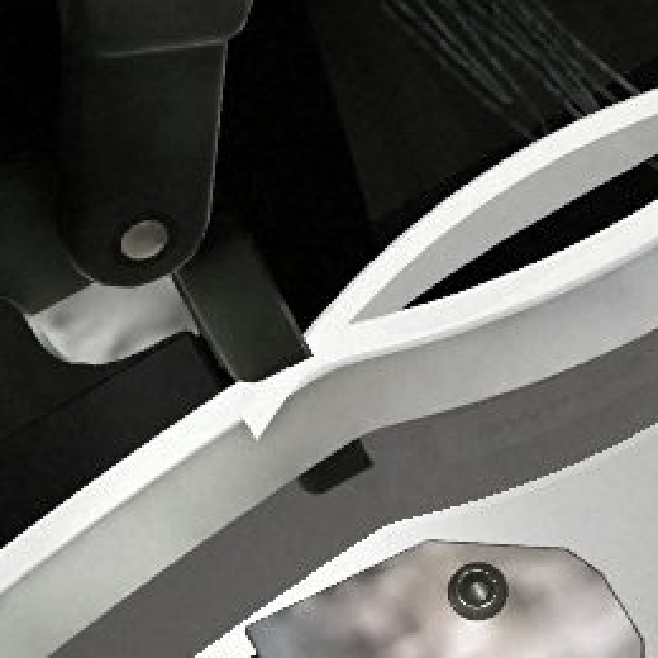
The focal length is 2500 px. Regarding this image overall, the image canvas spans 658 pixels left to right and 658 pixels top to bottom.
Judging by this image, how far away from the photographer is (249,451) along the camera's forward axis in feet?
0.70

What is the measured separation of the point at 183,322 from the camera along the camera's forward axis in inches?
8.35

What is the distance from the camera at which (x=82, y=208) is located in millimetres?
192

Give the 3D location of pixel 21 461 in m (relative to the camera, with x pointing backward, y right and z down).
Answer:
(-1.210, -0.149, 0.064)

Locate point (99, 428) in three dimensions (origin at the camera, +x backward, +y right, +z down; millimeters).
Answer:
(-1211, -111, 48)

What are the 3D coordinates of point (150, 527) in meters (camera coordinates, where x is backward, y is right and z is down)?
(-0.212, -0.015, 0.017)

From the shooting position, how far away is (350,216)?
1073 millimetres

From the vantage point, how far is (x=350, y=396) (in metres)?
0.21

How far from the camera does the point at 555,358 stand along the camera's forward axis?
0.701ft

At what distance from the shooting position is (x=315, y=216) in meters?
1.06

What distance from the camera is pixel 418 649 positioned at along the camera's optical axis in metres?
0.23

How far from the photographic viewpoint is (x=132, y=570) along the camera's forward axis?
0.691ft
